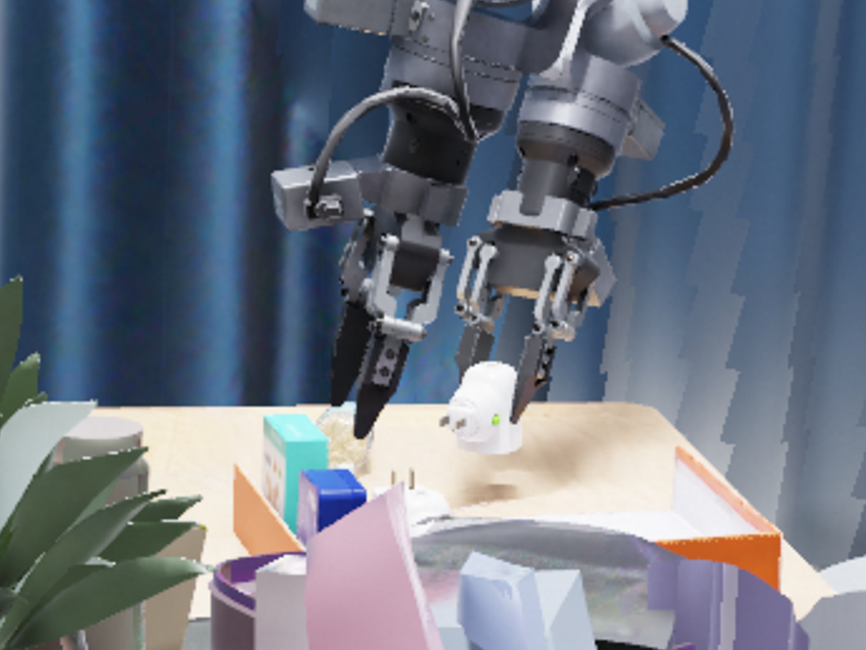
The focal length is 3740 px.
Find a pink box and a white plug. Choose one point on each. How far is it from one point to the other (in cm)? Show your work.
Pink box: at (350, 606), depth: about 164.2 cm
White plug: at (465, 412), depth: about 250.5 cm
Difference across the image: about 13.6 cm
Depth difference = 250.5 - 164.2 = 86.3 cm
Distance = sqrt(difference across the image^2 + depth difference^2) = sqrt(13.6^2 + 86.3^2) = 87.4 cm
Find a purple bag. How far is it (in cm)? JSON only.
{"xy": [751, 631], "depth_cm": 189.1}
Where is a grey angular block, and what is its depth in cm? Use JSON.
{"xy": [862, 638], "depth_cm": 189.8}
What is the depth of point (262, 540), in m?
2.369
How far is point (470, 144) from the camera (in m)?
2.084
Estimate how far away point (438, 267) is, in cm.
207.3
